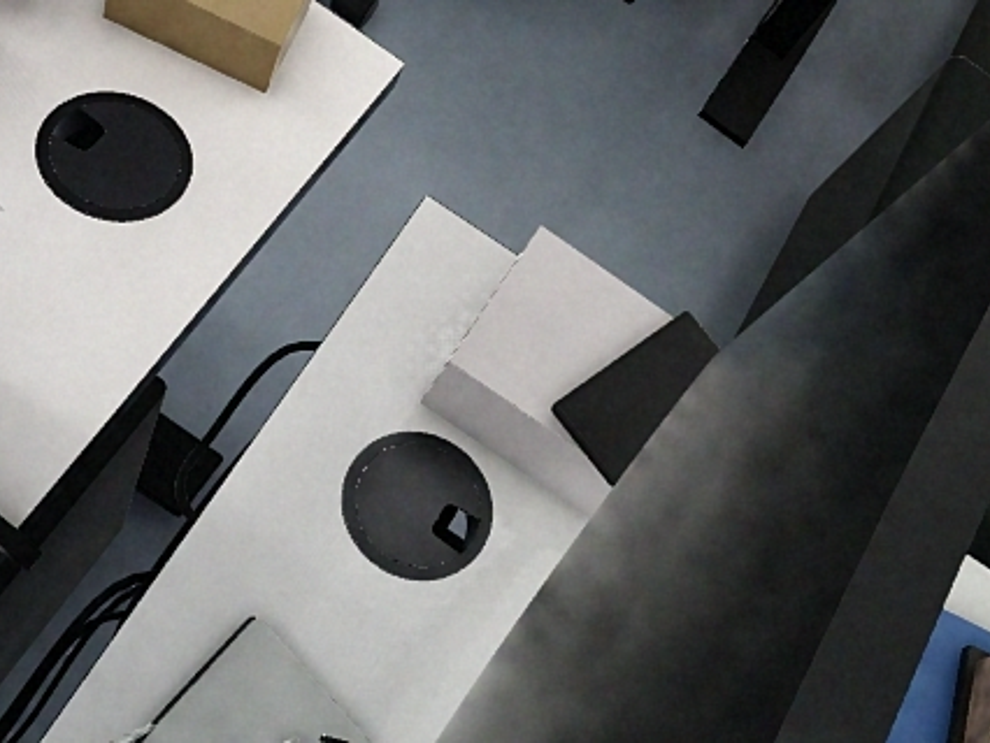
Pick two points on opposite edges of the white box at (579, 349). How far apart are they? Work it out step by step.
True size ~ 12.9 cm
Edge pixels: (505, 459), (624, 284)
Size in the image = sqrt((624 - 505)**2 + (459 - 284)**2) = 212 px
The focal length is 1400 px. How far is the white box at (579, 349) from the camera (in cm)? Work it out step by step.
Distance from the camera = focal length * true size / size in the image = 1400 * 12.9 / 212 = 85.2 cm
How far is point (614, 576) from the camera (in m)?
0.448
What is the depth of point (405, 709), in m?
0.763
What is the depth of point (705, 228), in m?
2.012
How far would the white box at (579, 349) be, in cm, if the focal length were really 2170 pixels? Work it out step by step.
Distance from the camera = focal length * true size / size in the image = 2170 * 12.9 / 212 = 132.0 cm
